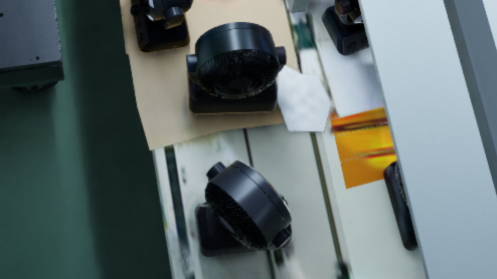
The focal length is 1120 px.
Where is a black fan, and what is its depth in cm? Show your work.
Pixel: (219, 82)
Edges: (187, 69), (283, 66)
Size in pixels = √((283 − 187)² + (69 − 66)²) = 96 px
Real size ≈ 21.5 cm
Depth = focal length × real size ÷ size in pixels = 1120 × 21.5 ÷ 96 = 250.8 cm
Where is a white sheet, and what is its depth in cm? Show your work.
Pixel: (297, 111)
Edges: (304, 74), (304, 132)
Size in pixels = 132 − 74 = 58 px
Real size ≈ 14.2 cm
Depth = focal length × real size ÷ size in pixels = 1120 × 14.2 ÷ 58 = 274.2 cm
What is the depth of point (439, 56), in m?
2.130
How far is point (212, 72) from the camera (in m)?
2.357
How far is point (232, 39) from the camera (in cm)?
234.8
